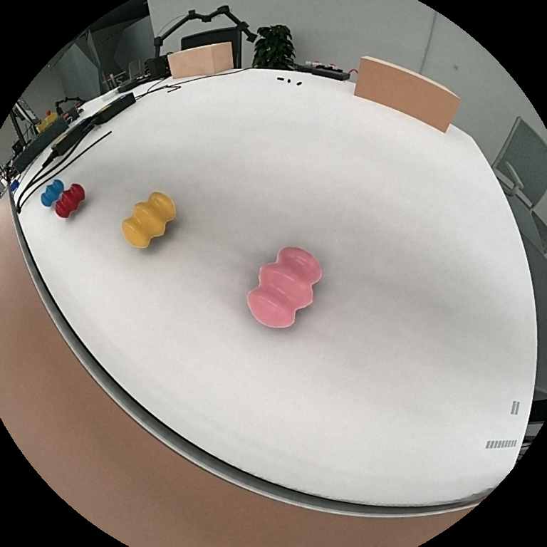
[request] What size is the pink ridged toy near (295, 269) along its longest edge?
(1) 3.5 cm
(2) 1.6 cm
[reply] 1
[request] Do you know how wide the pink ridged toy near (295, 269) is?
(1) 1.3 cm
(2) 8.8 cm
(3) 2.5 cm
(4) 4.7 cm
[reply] 3
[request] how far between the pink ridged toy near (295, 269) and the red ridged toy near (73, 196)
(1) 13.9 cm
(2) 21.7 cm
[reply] 2
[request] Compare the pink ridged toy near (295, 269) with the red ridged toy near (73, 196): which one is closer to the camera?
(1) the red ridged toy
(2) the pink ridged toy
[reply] 2
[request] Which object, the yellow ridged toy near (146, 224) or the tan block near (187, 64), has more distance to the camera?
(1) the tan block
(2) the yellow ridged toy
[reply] 1
